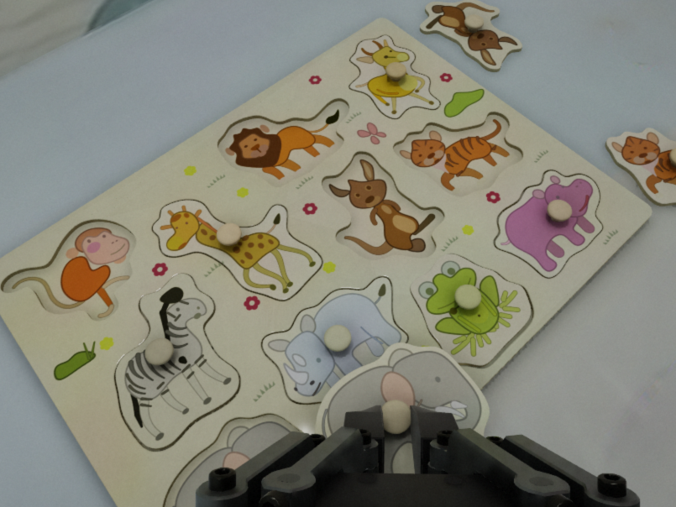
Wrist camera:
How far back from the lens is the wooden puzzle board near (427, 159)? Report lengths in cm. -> 33 centimeters
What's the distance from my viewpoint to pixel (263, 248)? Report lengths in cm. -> 30 centimeters
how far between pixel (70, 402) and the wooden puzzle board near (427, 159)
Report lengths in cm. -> 22 centimeters
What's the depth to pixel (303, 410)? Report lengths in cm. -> 26 centimeters
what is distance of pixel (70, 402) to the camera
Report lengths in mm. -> 268 millimeters
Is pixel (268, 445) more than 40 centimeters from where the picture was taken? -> nope
